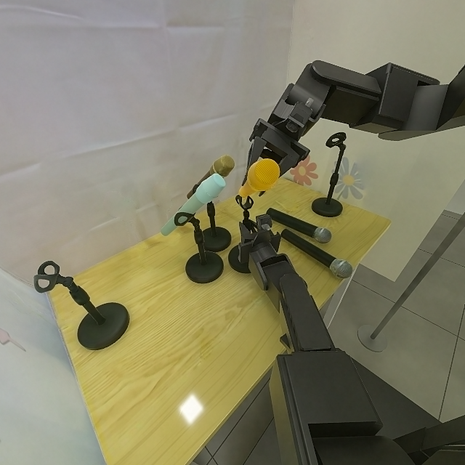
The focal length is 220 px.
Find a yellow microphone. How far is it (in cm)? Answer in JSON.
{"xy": [266, 175], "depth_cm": 31.4}
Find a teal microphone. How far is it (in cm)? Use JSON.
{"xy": [217, 184], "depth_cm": 44.7}
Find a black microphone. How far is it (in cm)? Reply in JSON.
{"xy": [301, 243], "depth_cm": 66.6}
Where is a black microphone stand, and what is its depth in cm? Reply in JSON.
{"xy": [106, 324], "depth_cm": 51.0}
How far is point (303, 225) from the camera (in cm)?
71.7
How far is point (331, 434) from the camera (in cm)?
24.8
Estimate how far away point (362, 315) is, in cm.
129.4
